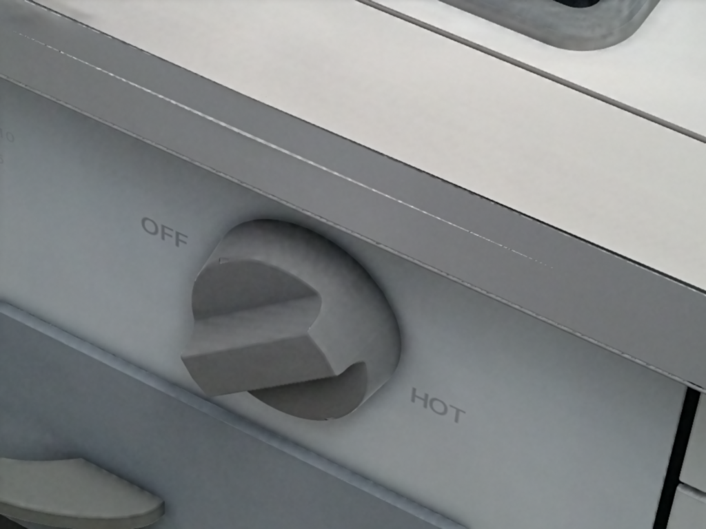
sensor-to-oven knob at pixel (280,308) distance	45.6 centimeters
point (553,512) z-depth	47.1 centimeters
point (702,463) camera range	43.7 centimeters
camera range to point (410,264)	44.6 centimeters
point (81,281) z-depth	50.9 centimeters
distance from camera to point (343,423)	49.1 centimeters
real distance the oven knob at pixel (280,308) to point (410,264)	3.0 centimeters
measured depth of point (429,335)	45.7 centimeters
